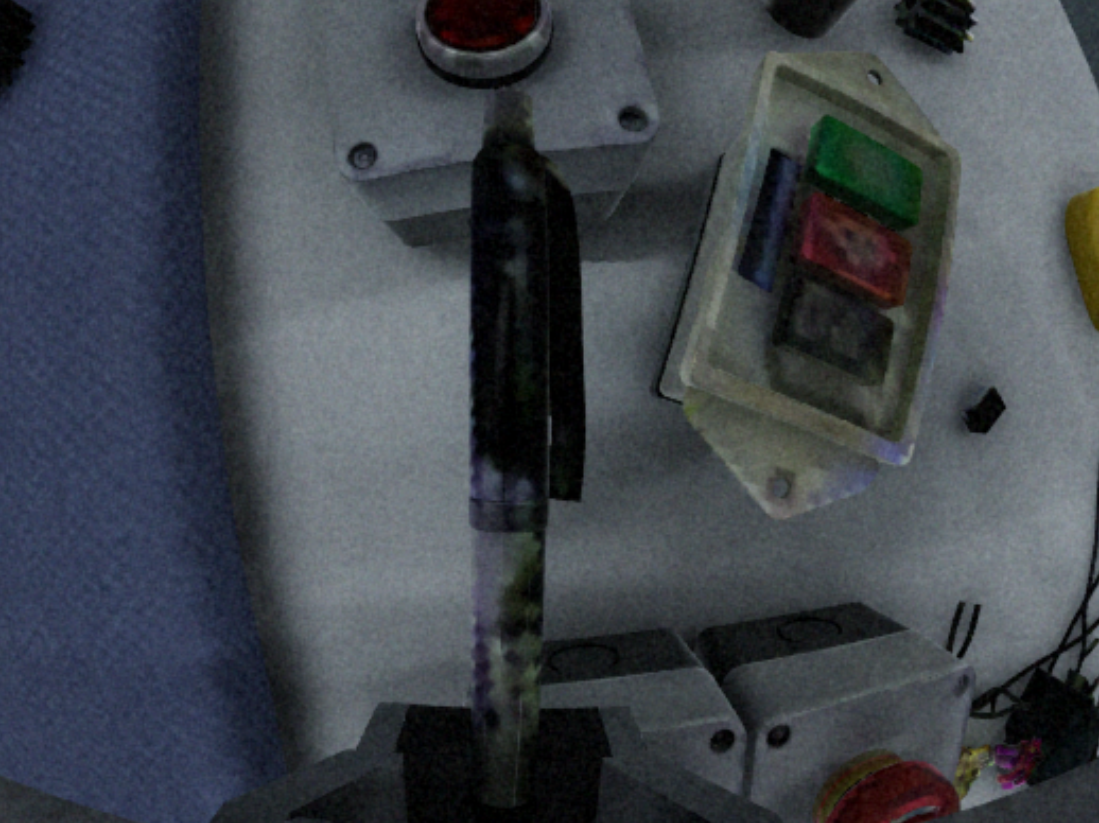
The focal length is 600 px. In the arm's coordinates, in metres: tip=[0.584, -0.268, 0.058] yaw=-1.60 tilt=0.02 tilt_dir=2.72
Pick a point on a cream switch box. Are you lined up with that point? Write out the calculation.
Cream switch box: pixel (851, 194)
Going straight down, the gripper lands at: (513, 572)
Error right in the image ≈ 0.072 m
Error up in the image ≈ 0.100 m
Image right, in the arm's axes = (cos(yaw), sin(yaw)) = (cos(-1.60), sin(-1.60)) = (-0.029, -1.000)
Image up, in the arm's axes = (-sin(yaw), cos(yaw)) = (1.000, -0.029)
Move = error right × image right + error up × image up = 0.072 × (-0.029, -1.000) + 0.100 × (1.000, -0.029) = (0.098, -0.075) m
New position = tip + move = (0.584, -0.268) + (0.098, -0.075) = (0.682, -0.343) m
Distance to move = √(0.098² + (-0.075)²) = 0.123 m
Lined up (within 0.02 m)? 0.123 ≥ 0.02, so no
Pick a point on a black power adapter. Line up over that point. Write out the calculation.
Black power adapter: pixel (1036, 741)
Going straight down, the gripper lands at: (513, 572)
Error right in the image ≈ 0.224 m
Error up in the image ≈ -0.076 m
Image right, in the arm's axes = (cos(yaw), sin(yaw)) = (cos(-1.60), sin(-1.60)) = (-0.029, -1.000)
Image up, in the arm's axes = (-sin(yaw), cos(yaw)) = (1.000, -0.029)
Move = error right × image right + error up × image up = 0.224 × (-0.029, -1.000) + (-0.076) × (1.000, -0.029) = (-0.082, -0.222) m
New position = tip + move = (0.584, -0.268) + (-0.082, -0.222) = (0.502, -0.490) m
Distance to move = √((-0.082)² + (-0.222)²) = 0.237 m
Lined up before moving (within 0.02 m)? 0.237 ≥ 0.02, so no
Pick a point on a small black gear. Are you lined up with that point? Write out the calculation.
Small black gear: pixel (945, 22)
Going straight down, the gripper lands at: (513, 572)
Error right in the image ≈ 0.165 m
Error up in the image ≈ 0.209 m
Image right, in the arm's axes = (cos(yaw), sin(yaw)) = (cos(-1.60), sin(-1.60)) = (-0.029, -1.000)
Image up, in the arm's axes = (-sin(yaw), cos(yaw)) = (1.000, -0.029)
Move = error right × image right + error up × image up = 0.165 × (-0.029, -1.000) + 0.209 × (1.000, -0.029) = (0.204, -0.171) m
New position = tip + move = (0.584, -0.268) + (0.204, -0.171) = (0.788, -0.439) m
Distance to move = √(0.204² + (-0.171)²) = 0.266 m
Lined up (within 0.02 m)? 0.266 ≥ 0.02, so no
